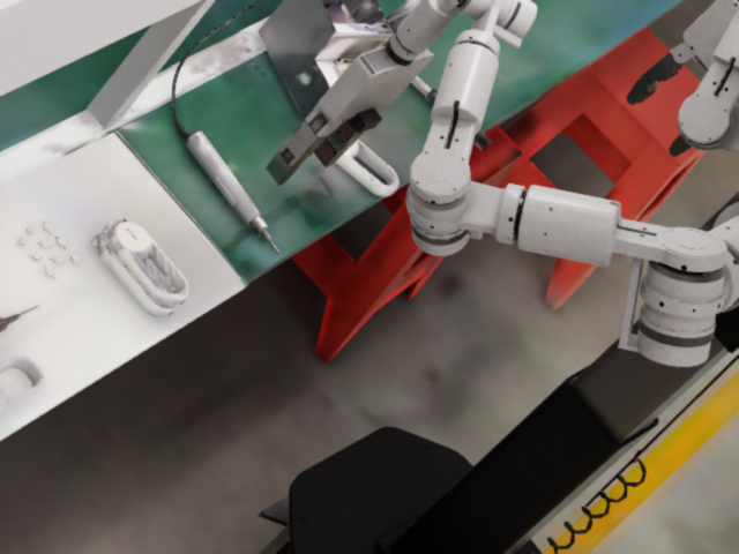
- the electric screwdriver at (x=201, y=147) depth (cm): 450
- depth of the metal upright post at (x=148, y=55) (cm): 435
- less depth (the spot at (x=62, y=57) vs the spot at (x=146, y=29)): spot at (x=62, y=57)
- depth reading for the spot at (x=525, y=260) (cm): 616
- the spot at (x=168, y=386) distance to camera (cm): 530
